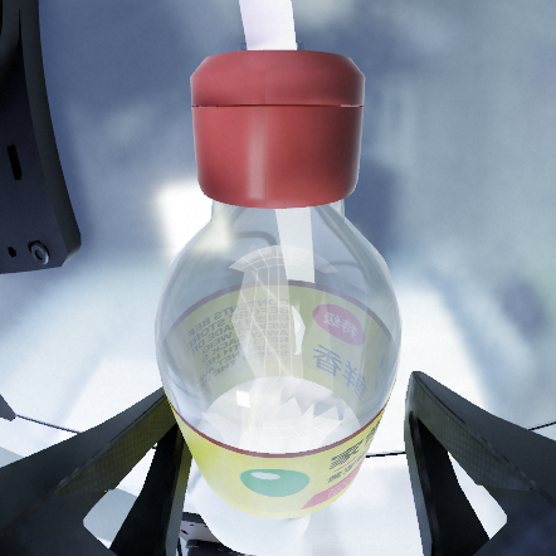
I'd like to know the width of the bottle at (288,396). Measure in centimetres. Answer in a sentence.
It measures about 4.6 cm.
For the bottle at (288,396) and the white fork at (274,28), whose distance to the camera is larger? Tell me briefly.
Probably the white fork.
Based on this photo, what's the distance between the bottle at (288,396) and the white fork at (274,28) in centimetres? Tell me briefly.
Around 9.0 cm.
